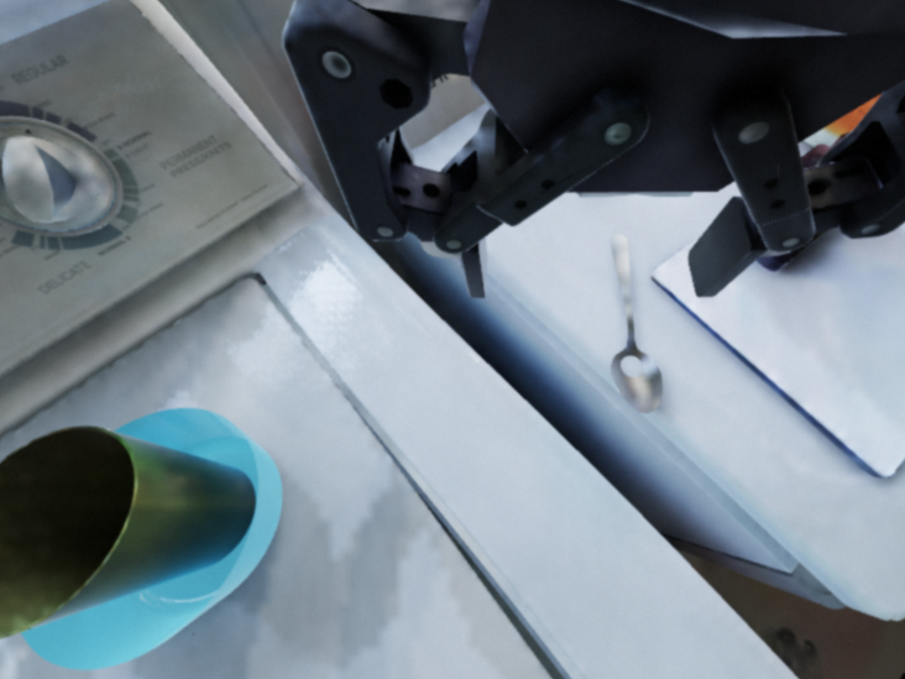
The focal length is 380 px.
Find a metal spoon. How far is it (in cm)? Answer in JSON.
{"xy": [648, 386], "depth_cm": 26.6}
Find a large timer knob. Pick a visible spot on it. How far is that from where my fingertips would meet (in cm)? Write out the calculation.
Where the fingertips would meet: pixel (586, 290), depth ~ 17.0 cm
Large timer knob: pixel (0, 158), depth ~ 23.1 cm
Ahead = object depth - fingertip depth = 23.1 - 17.0 = 6.1 cm
Right of the fingertips ~ -34.7 cm
Down from the fingertips ~ -8.5 cm
Distance = sqrt(ahead**2 + right**2 + down**2) = sqrt(6.1**2 + (-34.7)**2 + (-8.5)**2) = 36.2 cm
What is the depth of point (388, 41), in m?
0.063
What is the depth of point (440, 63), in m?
0.072
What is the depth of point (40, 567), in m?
0.175
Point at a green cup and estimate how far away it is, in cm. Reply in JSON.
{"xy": [78, 490], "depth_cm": 19.4}
